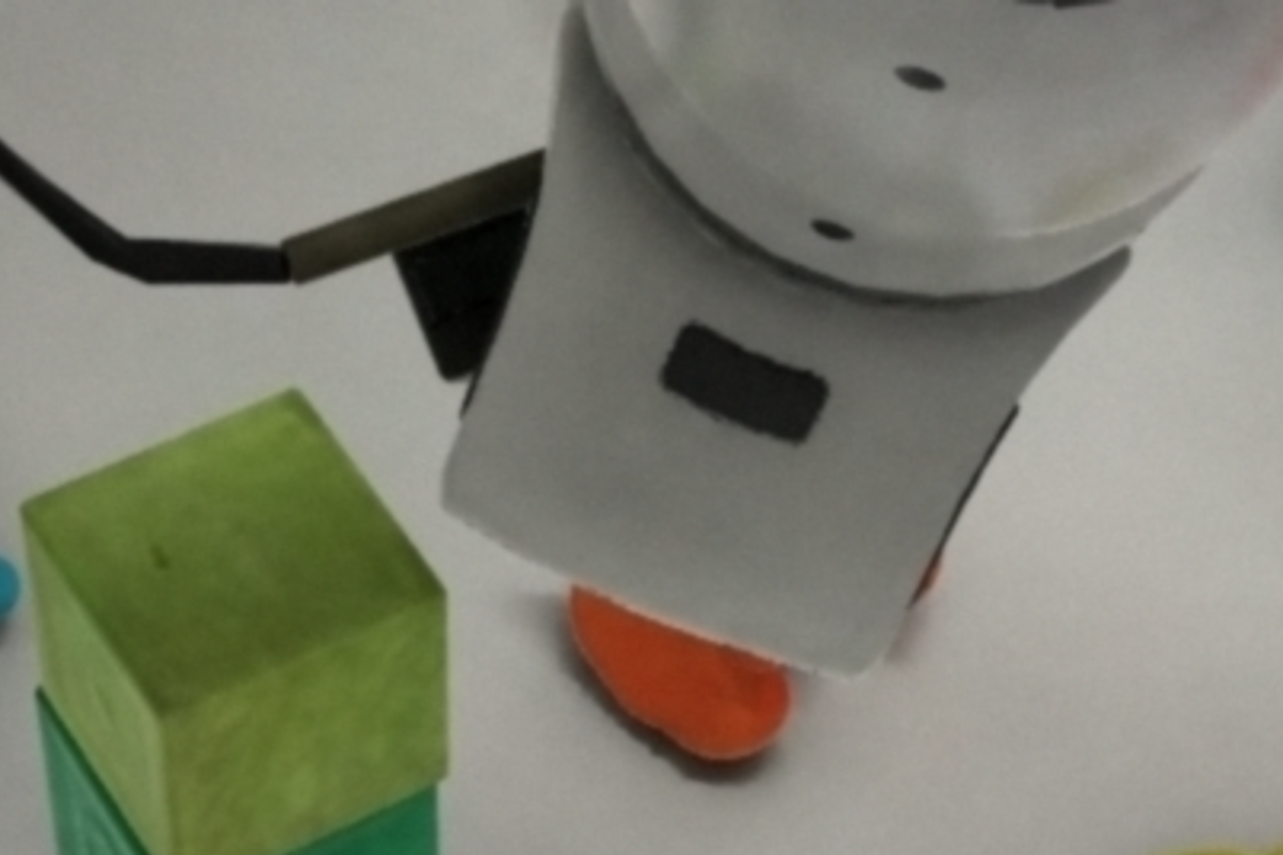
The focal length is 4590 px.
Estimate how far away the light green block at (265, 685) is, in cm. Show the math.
Real size ~ 7.5 cm
Edges: (154, 447), (334, 832)
Size in pixels = sqrt((334 - 154)**2 + (832 - 447)**2) = 425 px
Distance = focal length * real size / size in pixels = 4590 * 7.5 / 425 = 81.0 cm
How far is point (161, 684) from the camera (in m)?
0.759
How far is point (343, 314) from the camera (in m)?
1.097
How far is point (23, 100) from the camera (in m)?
1.136
